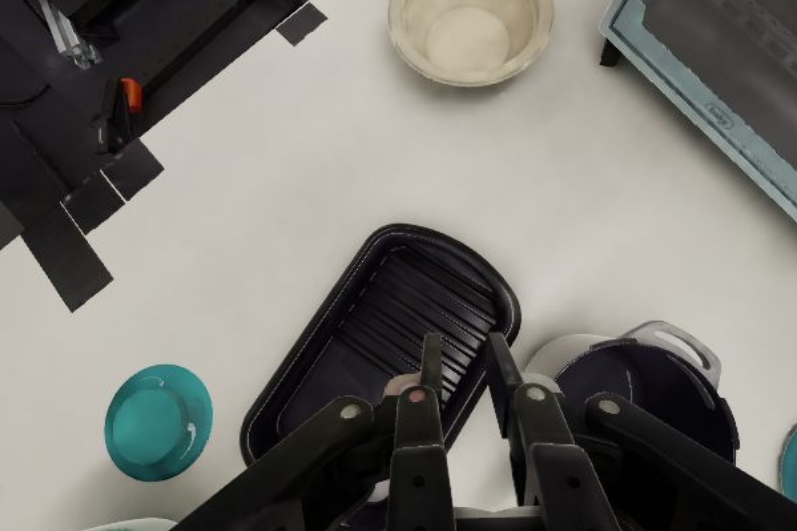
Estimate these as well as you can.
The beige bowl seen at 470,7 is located 37 centimetres from the end effector's fingertips.
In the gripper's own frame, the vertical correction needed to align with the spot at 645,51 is 19 centimetres up.
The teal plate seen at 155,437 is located 31 centimetres from the end effector's fingertips.
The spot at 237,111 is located 35 centimetres from the end effector's fingertips.
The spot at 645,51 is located 31 centimetres from the end effector's fingertips.
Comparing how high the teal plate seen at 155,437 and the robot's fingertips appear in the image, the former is lower.
